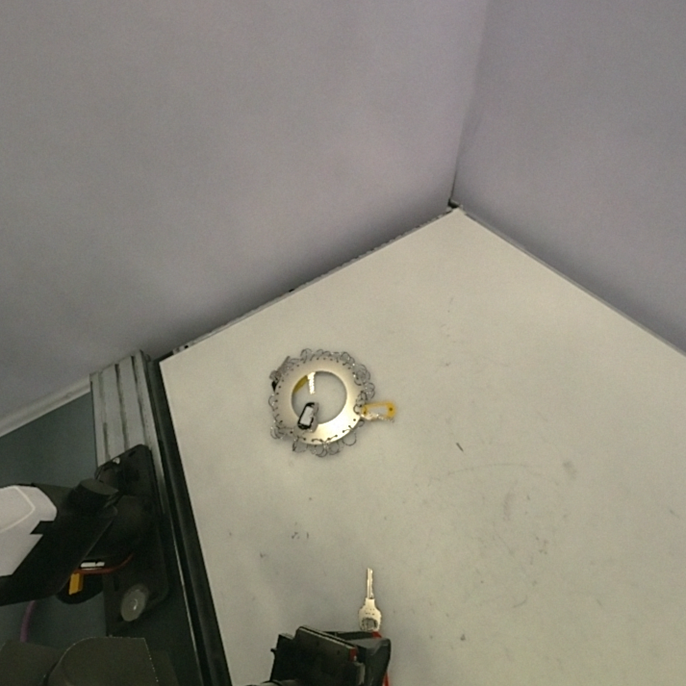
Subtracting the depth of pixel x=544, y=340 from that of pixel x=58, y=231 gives -8.5 centimeters.
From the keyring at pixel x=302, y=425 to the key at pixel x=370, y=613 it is 21.6 centimeters.
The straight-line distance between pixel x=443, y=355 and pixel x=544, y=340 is 16.2 centimeters.
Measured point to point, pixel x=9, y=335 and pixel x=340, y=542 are 54.8 centimeters apart.
